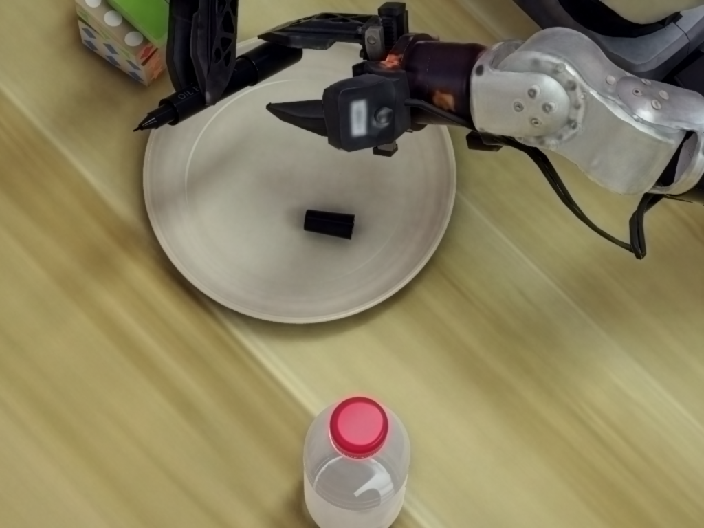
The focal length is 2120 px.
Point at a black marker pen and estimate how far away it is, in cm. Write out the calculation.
Pixel: (165, 113)
Edge pixels: (161, 99), (175, 125)
Size in pixels = sqrt((175 - 161)^2 + (125 - 99)^2) = 30 px
True size ≈ 1.7 cm
Distance from the camera = focal length * true size / size in pixels = 2120 * 1.7 / 30 = 120.1 cm
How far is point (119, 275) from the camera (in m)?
1.33
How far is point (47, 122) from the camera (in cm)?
135.9
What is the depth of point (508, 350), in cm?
131.4
